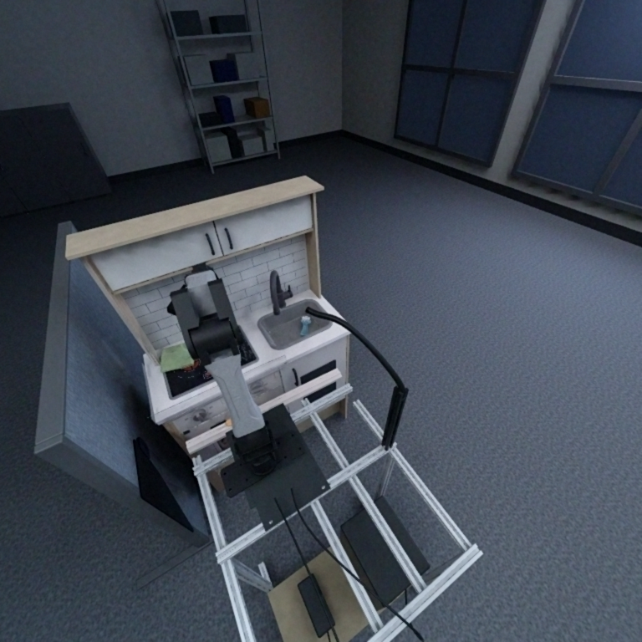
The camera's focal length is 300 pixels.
Prompt: From the camera's point of view, is the green cloth at pixel 175,354 more than 0.5 m away? Format: JSON
Response: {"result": true}

Prompt: Is the surface at 482,320 further back in the scene than the surface at 56,521? Format: JSON
Response: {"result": true}

Prompt: The surface at 343,436 — depth, in meters? Format: JSON
Response: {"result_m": 1.44}

Prompt: Would the surface at 515,394 be farther from the viewpoint than the surface at 52,382? Format: JSON
Response: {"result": true}

Prompt: Checking: how far is the surface at 5,549 from my camera right now, in meters? Format: JSON
Response: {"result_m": 1.17}

Prompt: How far apart, point to point, are the surface at 515,394 and the surface at 482,320, in meters? Format: JSON
Response: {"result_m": 0.54}

